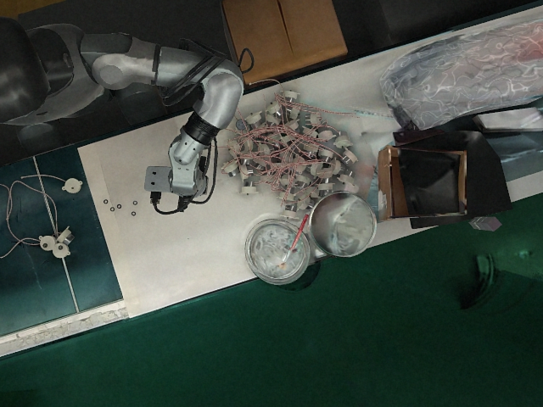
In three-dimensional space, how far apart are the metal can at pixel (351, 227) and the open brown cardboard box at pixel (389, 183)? around 0.12 m
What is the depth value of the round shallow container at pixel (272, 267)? around 1.33 m
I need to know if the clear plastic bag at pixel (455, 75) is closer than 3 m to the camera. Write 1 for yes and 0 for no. 1
